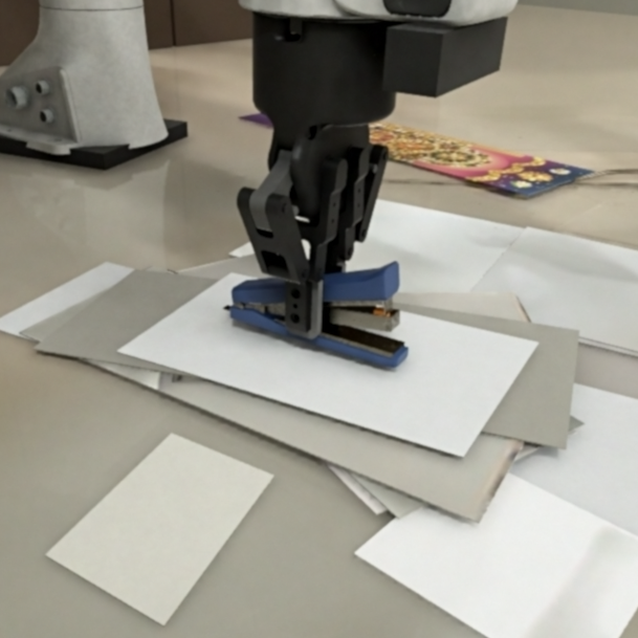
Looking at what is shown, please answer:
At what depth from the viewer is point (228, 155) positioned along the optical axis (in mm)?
909

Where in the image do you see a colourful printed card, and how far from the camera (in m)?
(466, 158), 0.898 m

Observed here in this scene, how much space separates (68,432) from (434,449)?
0.650 ft

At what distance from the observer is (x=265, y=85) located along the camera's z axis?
378 millimetres

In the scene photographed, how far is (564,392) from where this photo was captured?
0.42 metres

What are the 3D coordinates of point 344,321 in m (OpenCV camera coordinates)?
(0.015, 0.002, 0.444)

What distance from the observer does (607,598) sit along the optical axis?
306 mm

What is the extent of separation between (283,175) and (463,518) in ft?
0.62

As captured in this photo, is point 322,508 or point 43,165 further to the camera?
point 43,165

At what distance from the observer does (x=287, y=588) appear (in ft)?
1.02

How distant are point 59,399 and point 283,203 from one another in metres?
0.18

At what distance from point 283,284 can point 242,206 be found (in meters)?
0.09

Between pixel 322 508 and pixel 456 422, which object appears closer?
pixel 322 508

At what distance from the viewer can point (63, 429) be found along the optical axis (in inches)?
16.07

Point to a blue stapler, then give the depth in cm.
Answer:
[358, 294], 42.7 cm

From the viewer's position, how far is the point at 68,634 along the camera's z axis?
0.28 m

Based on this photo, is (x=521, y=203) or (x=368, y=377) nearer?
(x=368, y=377)

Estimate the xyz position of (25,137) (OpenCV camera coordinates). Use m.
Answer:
(-0.332, -0.203, 0.864)

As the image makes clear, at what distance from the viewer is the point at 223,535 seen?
0.34m
